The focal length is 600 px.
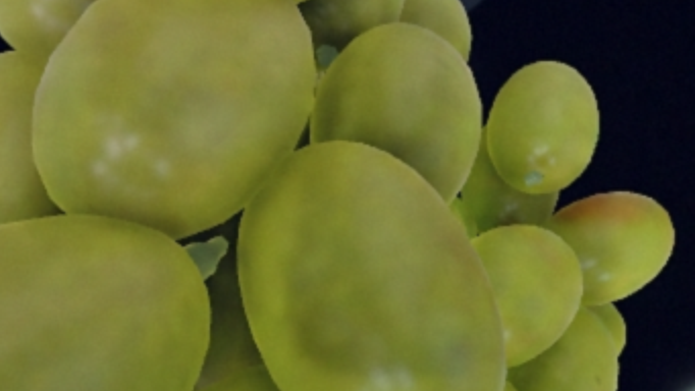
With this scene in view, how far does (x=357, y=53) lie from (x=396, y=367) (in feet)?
0.128

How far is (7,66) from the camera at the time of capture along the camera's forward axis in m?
0.057

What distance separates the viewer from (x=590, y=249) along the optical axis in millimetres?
99

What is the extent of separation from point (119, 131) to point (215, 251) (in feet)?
0.045

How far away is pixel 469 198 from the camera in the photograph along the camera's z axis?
115 mm

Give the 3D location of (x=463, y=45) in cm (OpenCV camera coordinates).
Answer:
(2.1, -2.7, 10.7)

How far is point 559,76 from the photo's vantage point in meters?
0.103

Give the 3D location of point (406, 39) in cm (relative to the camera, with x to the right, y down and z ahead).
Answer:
(0.7, -1.8, 6.8)

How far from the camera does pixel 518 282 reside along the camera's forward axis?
0.081 metres

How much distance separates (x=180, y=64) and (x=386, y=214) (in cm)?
1.8

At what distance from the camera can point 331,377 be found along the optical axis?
0.042 m

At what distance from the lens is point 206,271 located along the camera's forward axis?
5.0 cm

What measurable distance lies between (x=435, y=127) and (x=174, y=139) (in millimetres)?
28

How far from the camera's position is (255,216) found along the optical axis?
0.050 metres

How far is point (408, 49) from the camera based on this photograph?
0.066 metres

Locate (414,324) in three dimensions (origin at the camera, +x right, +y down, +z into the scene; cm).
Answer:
(0.5, 0.9, 4.1)
